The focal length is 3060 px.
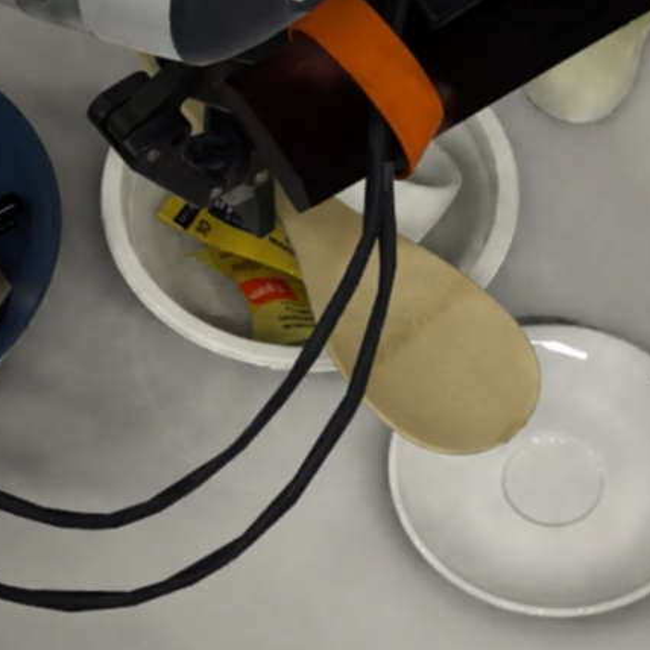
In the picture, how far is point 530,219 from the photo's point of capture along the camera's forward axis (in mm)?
1202

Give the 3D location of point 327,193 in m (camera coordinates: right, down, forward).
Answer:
(0.001, -0.038, 0.877)

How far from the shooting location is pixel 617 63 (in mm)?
1231

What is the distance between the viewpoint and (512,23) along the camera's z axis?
89.6cm

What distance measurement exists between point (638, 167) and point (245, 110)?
1.199 feet

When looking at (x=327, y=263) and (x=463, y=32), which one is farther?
(x=327, y=263)

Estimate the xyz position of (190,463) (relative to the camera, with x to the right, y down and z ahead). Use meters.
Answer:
(-0.050, 0.052, 1.147)

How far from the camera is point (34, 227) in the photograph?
45.25 inches

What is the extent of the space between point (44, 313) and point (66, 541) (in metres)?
0.100

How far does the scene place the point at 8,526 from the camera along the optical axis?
1.134m

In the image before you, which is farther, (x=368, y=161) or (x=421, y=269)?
(x=421, y=269)

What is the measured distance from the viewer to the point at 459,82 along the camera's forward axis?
0.888 m

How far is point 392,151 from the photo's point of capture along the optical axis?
88.3 cm

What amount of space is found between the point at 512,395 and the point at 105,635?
0.189 meters

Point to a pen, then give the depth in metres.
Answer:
(9, 207), 1.148 metres

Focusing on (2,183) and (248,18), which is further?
(2,183)

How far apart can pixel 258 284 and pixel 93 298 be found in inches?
2.59

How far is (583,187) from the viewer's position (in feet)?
3.969
